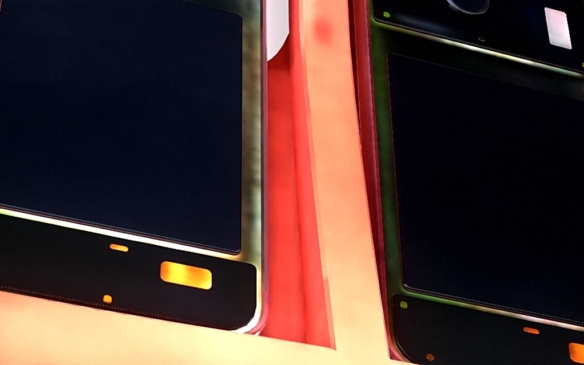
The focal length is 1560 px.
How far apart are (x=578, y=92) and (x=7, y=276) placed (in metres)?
0.186

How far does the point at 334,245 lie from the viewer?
14.69 inches

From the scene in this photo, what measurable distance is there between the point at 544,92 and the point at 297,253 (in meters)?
0.100

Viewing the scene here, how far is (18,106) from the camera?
371 millimetres

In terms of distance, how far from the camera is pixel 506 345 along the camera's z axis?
1.250 ft

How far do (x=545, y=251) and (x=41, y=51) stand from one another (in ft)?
0.456

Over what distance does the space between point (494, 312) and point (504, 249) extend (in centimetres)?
2.0

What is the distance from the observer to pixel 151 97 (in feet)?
1.273

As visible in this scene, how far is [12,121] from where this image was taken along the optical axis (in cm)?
36.8

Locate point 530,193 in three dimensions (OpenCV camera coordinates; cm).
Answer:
(6.4, 0.3, 41.6)

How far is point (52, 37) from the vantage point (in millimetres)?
388

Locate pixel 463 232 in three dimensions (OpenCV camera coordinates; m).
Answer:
(0.044, 0.013, 0.398)

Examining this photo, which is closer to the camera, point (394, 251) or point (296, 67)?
point (394, 251)

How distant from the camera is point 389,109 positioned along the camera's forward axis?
0.417 metres

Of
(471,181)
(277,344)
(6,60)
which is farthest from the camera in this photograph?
(471,181)

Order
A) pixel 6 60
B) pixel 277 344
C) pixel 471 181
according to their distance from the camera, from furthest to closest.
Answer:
pixel 471 181, pixel 6 60, pixel 277 344

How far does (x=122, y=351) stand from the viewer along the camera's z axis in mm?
333

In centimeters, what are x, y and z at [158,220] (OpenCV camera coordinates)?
(-3.1, 0.9, 36.6)

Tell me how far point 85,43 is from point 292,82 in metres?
0.059

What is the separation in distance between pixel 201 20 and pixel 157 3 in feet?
0.041

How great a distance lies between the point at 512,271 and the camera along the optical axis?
0.396 metres

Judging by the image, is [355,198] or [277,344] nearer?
[277,344]
